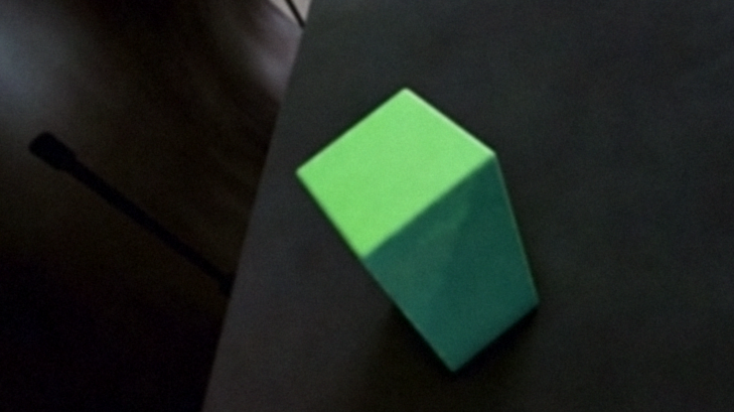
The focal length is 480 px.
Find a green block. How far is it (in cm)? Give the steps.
Pixel: (426, 177)
Endpoints: (371, 274), (500, 171)
Span in the image = √((500 - 371)² + (274 - 171)²) = 165 px
Real span ≈ 2.8 cm
Distance from the camera = focal length · real span / span in the image = 480 · 2.8 / 165 = 8.1 cm
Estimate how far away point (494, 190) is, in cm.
8.4
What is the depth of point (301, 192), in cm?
18.3
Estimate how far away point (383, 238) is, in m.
0.08
